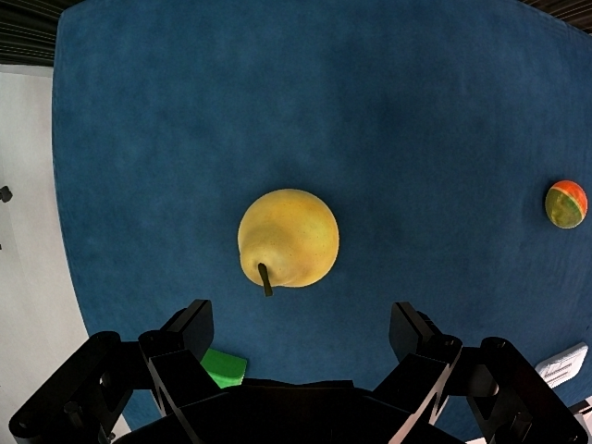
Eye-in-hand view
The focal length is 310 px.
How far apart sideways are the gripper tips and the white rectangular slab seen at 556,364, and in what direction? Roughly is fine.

right 36cm

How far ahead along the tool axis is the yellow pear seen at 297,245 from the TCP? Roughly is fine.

4cm

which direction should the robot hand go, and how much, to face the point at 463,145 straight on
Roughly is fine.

right 14cm, up 10cm

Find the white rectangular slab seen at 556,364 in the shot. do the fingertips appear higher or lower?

higher

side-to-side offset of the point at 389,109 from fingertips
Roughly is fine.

right 7cm

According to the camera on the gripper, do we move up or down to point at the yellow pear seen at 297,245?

up

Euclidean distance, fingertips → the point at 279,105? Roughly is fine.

16cm

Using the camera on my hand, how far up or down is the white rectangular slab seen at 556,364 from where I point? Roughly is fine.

down 18cm

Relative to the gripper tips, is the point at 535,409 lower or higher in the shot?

lower

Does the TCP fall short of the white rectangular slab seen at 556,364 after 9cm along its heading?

yes

